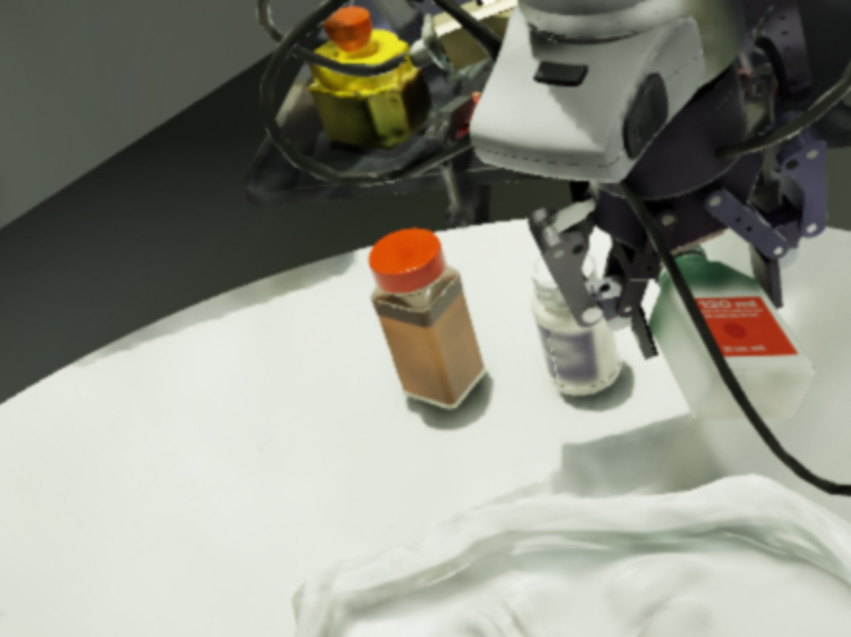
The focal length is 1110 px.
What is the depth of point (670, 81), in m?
0.414
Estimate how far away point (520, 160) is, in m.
0.412
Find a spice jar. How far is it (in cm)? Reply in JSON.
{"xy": [445, 376], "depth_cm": 67.0}
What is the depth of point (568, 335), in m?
0.647
